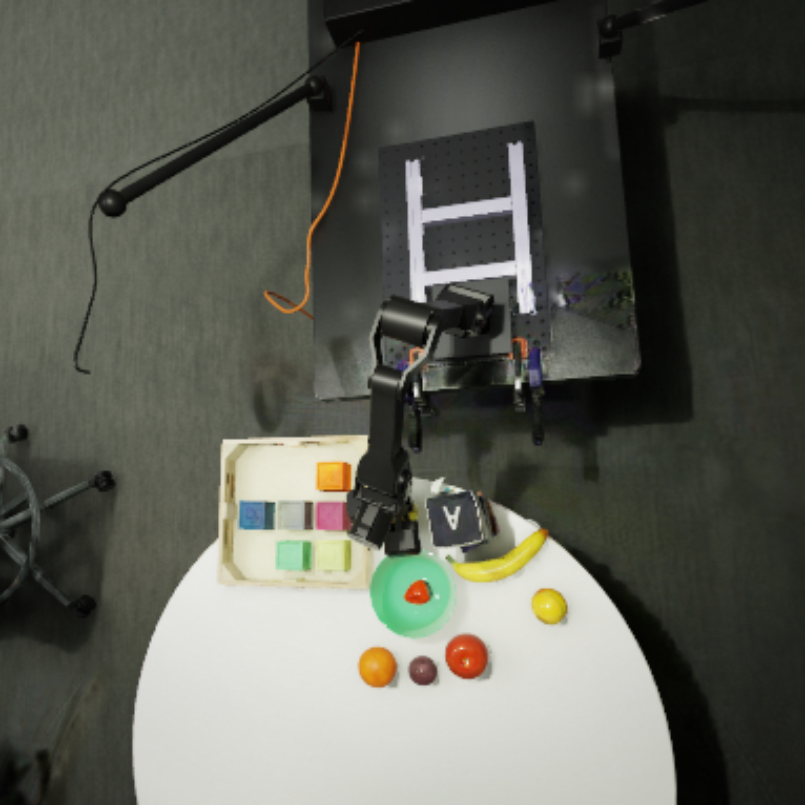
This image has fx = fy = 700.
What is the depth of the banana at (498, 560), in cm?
123.5
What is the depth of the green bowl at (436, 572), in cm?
127.5
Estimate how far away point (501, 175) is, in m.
1.329
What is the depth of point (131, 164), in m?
2.553
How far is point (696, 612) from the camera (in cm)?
182.8
